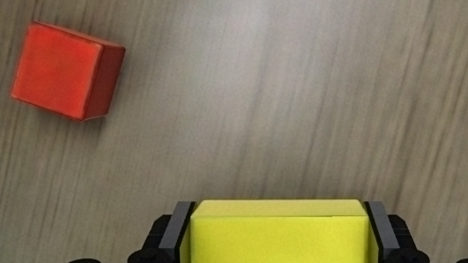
The red cube is the target. How far do I shift sideways and vertically to align? No need to be exact.
Left: 3 inches; up: 2 inches.

Tell me how far into the scene the red cube sits, measured from the camera. No need to be exact.
8 inches.

